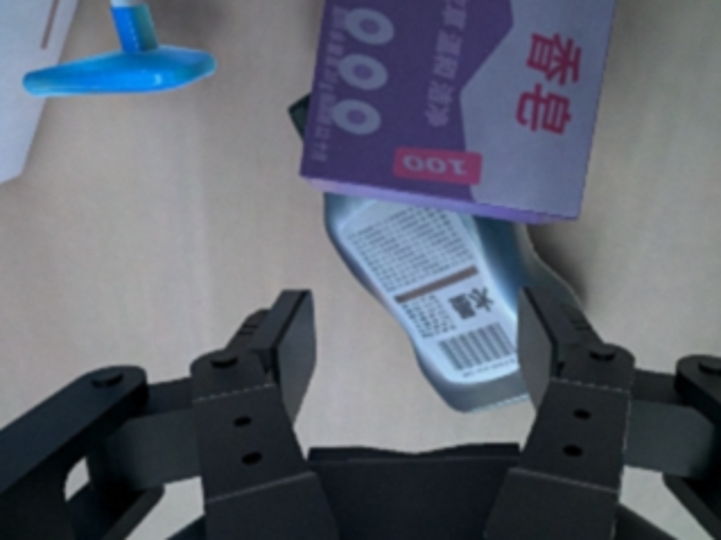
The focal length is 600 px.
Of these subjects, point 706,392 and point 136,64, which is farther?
point 136,64

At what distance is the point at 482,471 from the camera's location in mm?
80

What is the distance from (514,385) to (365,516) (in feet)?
0.48

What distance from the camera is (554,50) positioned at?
141 millimetres

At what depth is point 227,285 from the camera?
0.29 metres

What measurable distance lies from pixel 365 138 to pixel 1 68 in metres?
0.17

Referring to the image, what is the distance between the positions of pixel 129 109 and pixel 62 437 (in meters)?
0.19

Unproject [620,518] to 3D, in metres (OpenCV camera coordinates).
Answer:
(0.032, 0.030, 0.070)

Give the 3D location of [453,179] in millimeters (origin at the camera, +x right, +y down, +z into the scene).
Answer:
(23, -22, 143)

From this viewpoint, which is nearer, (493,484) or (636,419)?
(493,484)

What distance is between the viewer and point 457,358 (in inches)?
8.43

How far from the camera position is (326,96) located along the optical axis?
143mm

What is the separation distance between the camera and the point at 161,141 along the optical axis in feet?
0.86

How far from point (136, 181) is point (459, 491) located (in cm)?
23.9

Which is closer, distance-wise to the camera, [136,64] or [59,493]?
[59,493]

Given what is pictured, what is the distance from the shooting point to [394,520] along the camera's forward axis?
0.07m

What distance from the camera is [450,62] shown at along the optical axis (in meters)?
0.14

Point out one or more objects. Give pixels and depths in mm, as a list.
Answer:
- purple small package (428, 21): 141 mm
